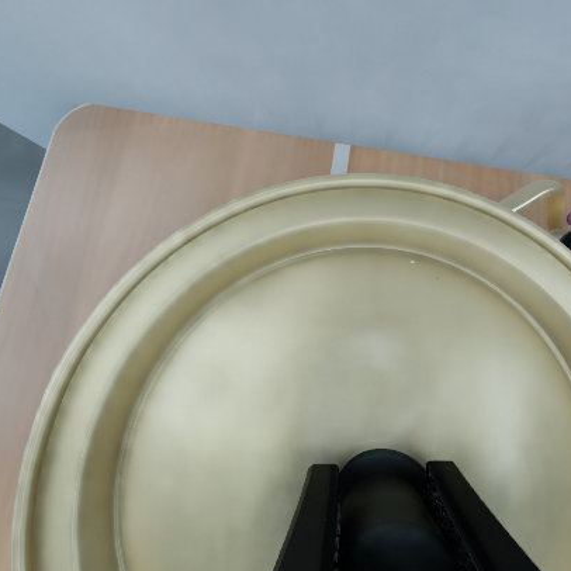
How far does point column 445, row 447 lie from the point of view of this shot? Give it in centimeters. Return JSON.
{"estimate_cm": 8.0}

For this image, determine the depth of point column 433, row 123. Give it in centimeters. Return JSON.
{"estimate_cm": 18.8}

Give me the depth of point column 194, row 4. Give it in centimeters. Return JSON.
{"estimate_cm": 15.5}

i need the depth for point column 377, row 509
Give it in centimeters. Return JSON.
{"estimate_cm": 6.4}

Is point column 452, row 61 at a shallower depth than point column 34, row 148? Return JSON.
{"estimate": true}

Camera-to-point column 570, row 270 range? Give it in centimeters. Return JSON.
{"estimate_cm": 8.0}

